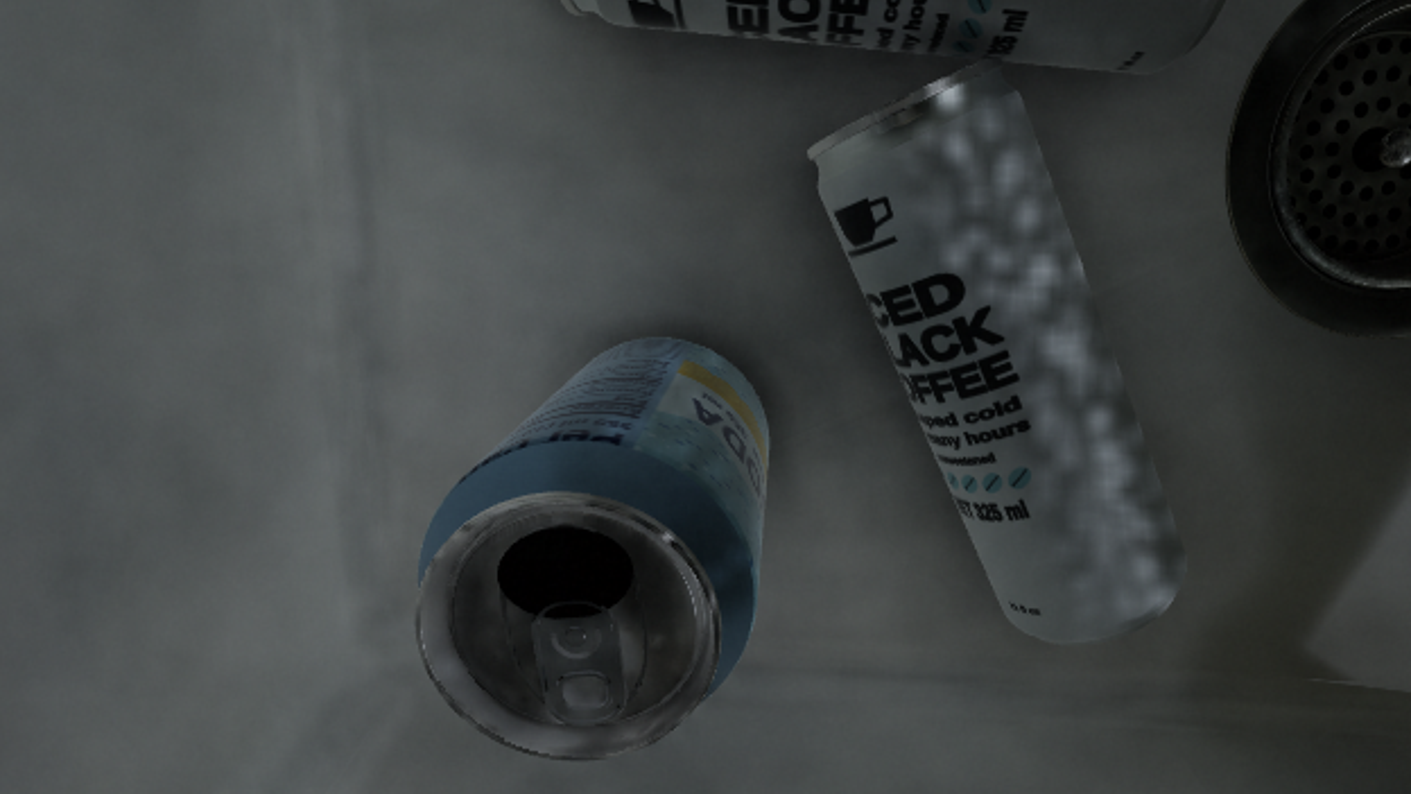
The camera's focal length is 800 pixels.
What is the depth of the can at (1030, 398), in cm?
20.8
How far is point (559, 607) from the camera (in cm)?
14.6
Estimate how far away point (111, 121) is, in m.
0.155
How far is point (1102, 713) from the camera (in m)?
0.282
